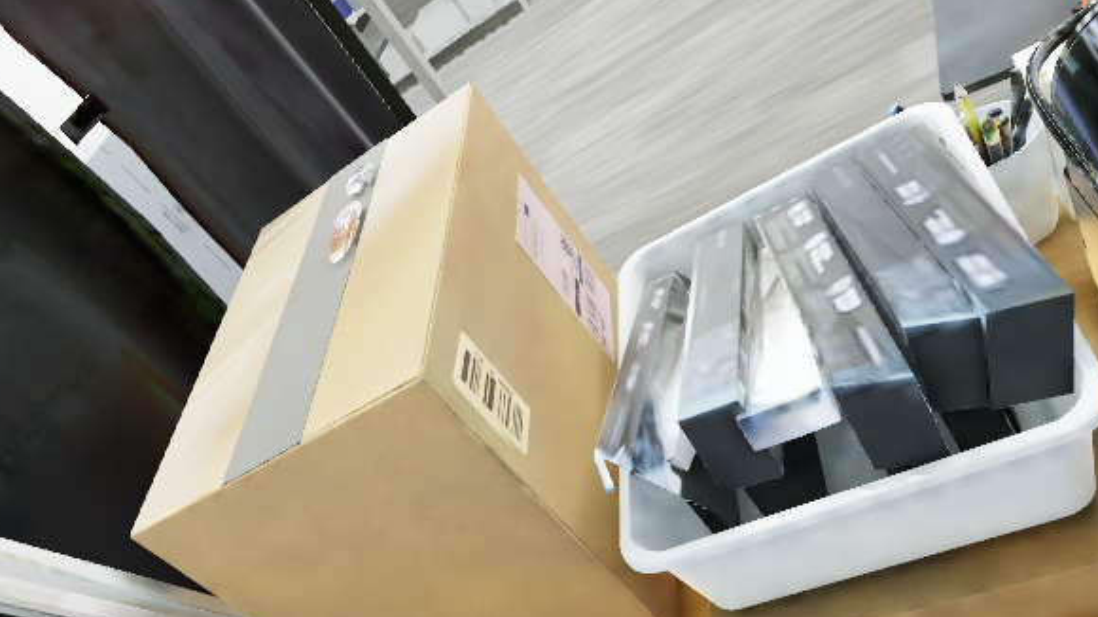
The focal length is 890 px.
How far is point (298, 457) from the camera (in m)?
0.540
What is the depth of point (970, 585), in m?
0.503
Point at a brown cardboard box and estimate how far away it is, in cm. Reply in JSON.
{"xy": [474, 315], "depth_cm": 58.0}
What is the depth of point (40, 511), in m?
0.861
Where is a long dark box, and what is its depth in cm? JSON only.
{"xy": [847, 347], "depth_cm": 47.4}
